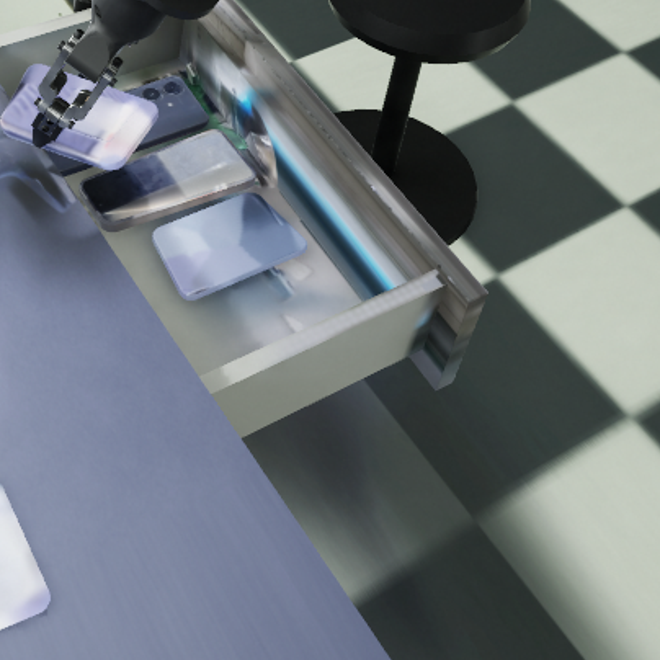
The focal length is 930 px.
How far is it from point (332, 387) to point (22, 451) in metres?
0.286

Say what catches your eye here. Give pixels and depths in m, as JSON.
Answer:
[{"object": "pale blue phone", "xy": [214, 234], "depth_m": 0.862}, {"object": "stool", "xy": [463, 13], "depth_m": 1.476}, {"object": "dark phone", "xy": [157, 172], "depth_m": 0.892}]

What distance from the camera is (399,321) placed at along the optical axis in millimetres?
765

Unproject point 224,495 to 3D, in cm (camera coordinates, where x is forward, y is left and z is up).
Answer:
(59.5, 6.7, -10.4)

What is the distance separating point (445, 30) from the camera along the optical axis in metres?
1.450

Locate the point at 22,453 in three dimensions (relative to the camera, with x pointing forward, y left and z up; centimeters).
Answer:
(59.1, 19.8, -7.9)

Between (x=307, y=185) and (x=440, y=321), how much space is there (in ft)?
0.605

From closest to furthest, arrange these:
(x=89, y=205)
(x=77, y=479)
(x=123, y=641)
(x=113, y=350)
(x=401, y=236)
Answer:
(x=123, y=641) < (x=77, y=479) < (x=113, y=350) < (x=401, y=236) < (x=89, y=205)

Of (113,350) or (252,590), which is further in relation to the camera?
(113,350)

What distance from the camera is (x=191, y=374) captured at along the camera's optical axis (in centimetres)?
64.0

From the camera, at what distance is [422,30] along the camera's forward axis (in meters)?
1.443

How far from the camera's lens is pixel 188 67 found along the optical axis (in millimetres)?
978

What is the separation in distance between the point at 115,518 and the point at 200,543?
55 mm

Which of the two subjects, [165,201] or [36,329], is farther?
[165,201]

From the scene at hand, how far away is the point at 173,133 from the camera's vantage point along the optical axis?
0.923 meters

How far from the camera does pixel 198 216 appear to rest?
34.32 inches

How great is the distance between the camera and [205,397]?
24.87 inches

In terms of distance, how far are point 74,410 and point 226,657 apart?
0.186m
